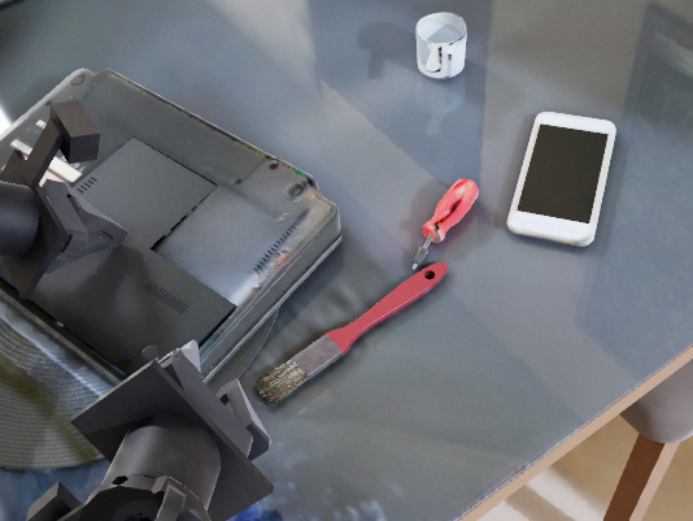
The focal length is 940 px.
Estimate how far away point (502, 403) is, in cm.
70.6
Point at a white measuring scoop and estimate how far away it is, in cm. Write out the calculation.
Pixel: (444, 38)
Edges: (441, 12), (441, 79)
Span in pixels = 79 − 12 = 67 px
True span ≈ 6.6 cm
Distance = focal length × true span ÷ span in pixels = 940 × 6.6 ÷ 67 = 92.6 cm
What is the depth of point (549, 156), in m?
0.839
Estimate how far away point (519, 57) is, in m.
0.938
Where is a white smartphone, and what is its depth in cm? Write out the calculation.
Pixel: (550, 177)
Edges: (521, 169), (604, 186)
Span in pixels = √((604 − 521)² + (186 − 169)²) = 85 px
True span ≈ 7.1 cm
Distance = focal length × true span ÷ span in pixels = 940 × 7.1 ÷ 85 = 78.5 cm
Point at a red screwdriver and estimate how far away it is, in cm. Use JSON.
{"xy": [432, 231], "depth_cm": 79.6}
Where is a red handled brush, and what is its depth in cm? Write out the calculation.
Pixel: (415, 287)
Edges: (261, 396), (445, 264)
Span in pixels = √((445 − 261)² + (396 − 264)²) = 226 px
True span ≈ 19.1 cm
Distance = focal length × true span ÷ span in pixels = 940 × 19.1 ÷ 226 = 79.4 cm
